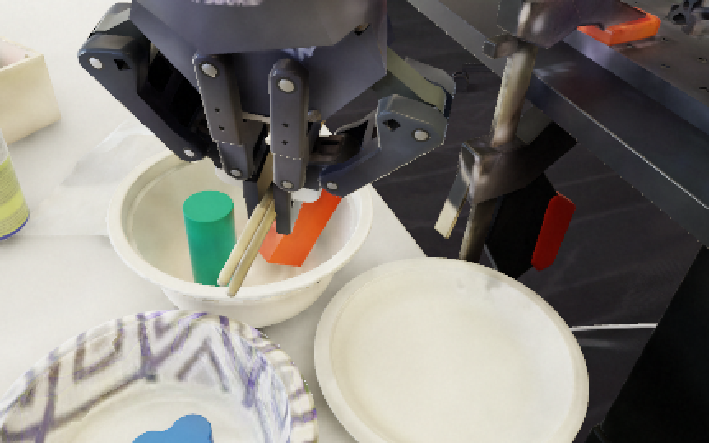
Q: which is deeper the wooden chopsticks at pixel (249, 229) or the cream plate at pixel (497, 376)
A: the cream plate
Q: What's the camera's distance to point (538, 144)?
A: 360mm
Q: Say the depth of point (216, 65).
A: 194mm
Q: Which is nearer in depth, point (111, 51) or point (46, 10)?
A: point (111, 51)
Q: Give me the range from the camera to point (229, 88).
A: 202mm
